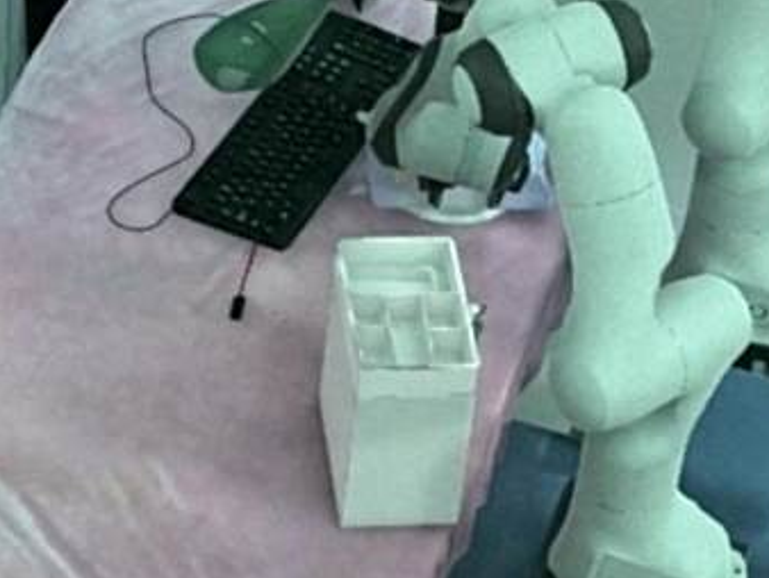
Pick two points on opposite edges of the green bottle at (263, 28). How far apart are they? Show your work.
Physical span ≈ 9.4 cm
Edge pixels: (251, 4), (284, 70)
Apparent span = sqrt((284 - 251)^2 + (70 - 4)^2) = 74 px
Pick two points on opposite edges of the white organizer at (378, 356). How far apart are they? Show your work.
Physical span ≈ 32.9 cm
Edge pixels: (383, 525), (415, 236)
Apparent span = sqrt((415 - 383)^2 + (525 - 236)^2) = 291 px
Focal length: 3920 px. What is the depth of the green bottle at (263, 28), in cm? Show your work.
Distance = focal length * physical span / apparent span = 3920 * 9.4 / 74 = 497.9 cm
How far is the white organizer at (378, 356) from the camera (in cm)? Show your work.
Distance = focal length * physical span / apparent span = 3920 * 32.9 / 291 = 443.2 cm
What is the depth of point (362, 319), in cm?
439.8
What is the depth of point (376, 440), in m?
4.356
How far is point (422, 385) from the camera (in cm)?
431.5
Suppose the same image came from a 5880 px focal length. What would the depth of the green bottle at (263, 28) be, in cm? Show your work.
Distance = focal length * physical span / apparent span = 5880 * 9.4 / 74 = 746.9 cm
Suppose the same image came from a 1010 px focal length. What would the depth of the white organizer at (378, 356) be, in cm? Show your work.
Distance = focal length * physical span / apparent span = 1010 * 32.9 / 291 = 114.2 cm
